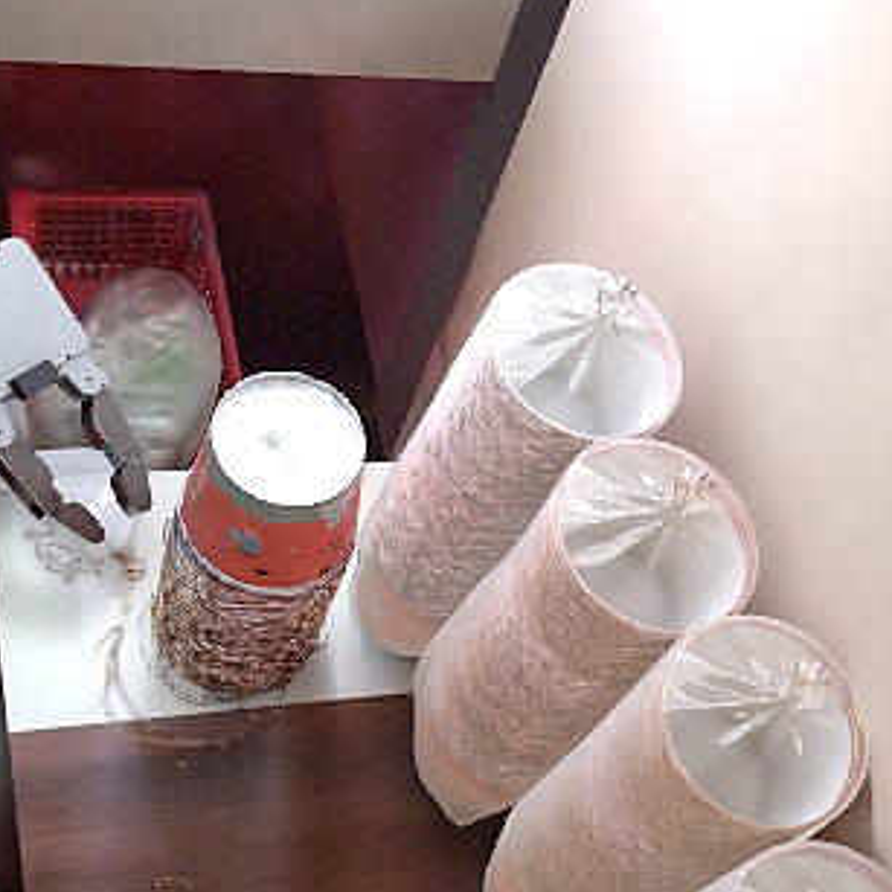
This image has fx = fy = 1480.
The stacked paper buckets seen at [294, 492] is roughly 0.15 m across.
